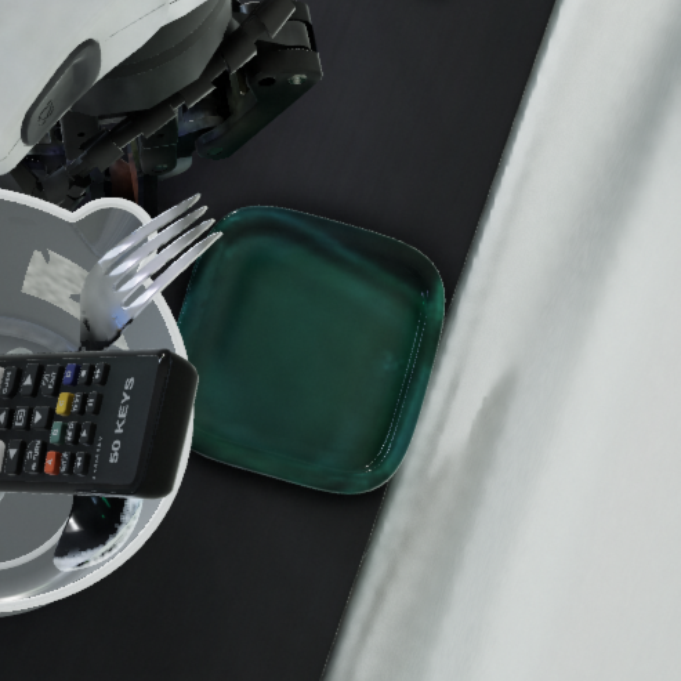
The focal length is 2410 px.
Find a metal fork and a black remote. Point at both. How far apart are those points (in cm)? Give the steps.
Metal fork: pixel (98, 308), depth ~ 71.8 cm
Black remote: pixel (79, 413), depth ~ 70.5 cm
Gap across the image ~ 3.1 cm
Depth gap = 71.8 - 70.5 = 1.3 cm
Total distance = sqrt(gap across the image**2 + depth gap**2) = sqrt(3.1**2 + 1.3**2) = 3.4 cm
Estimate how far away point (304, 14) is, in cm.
75.8
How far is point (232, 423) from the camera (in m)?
0.822
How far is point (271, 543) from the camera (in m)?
0.814
